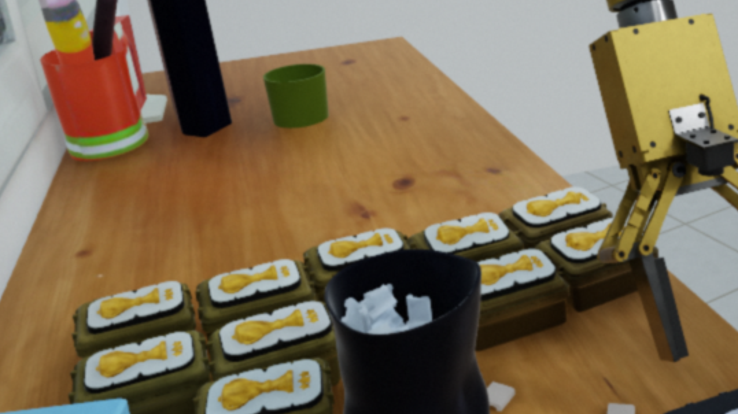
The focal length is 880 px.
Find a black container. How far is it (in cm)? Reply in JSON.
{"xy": [420, 391], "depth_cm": 54.2}
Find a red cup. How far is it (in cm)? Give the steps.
Location: (100, 91)
Opposite edges: (85, 63), (109, 157)
Size in the image = √((109 − 85)² + (157 − 63)²) = 97 px
Real size ≈ 13.2 cm
Distance from the camera = focal length × real size / size in the image = 880 × 13.2 / 97 = 119.8 cm
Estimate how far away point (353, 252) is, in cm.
78.9
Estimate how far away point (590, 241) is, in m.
0.78
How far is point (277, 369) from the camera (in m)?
0.64
